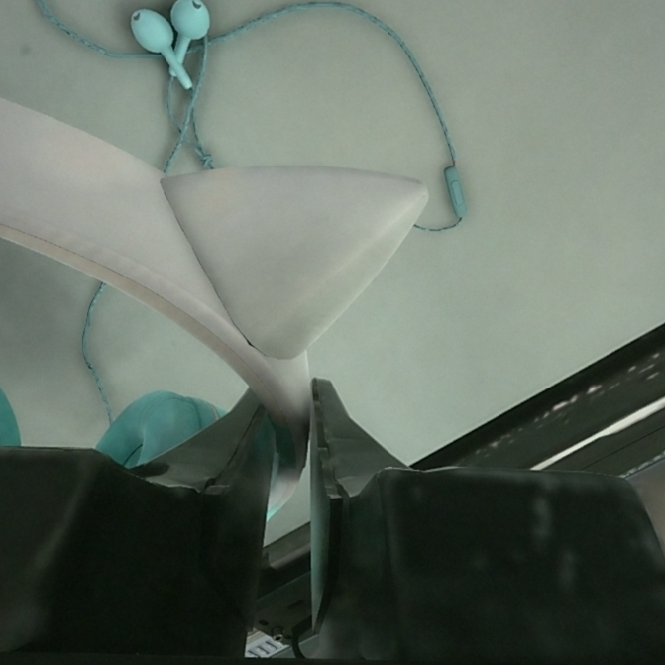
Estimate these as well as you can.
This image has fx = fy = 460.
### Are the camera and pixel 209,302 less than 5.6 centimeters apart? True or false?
False.

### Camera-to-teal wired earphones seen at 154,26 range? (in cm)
~17.7 centimeters.

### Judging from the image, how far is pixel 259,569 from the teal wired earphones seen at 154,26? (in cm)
~19.8 centimeters.

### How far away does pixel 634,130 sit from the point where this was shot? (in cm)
~24.4 centimeters.

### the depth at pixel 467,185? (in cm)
~24.5 centimeters.

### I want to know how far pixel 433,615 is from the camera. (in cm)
~2.9 centimeters.

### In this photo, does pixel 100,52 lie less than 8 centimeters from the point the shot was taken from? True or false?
False.

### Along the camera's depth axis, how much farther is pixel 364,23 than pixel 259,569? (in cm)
~8.1 centimeters.

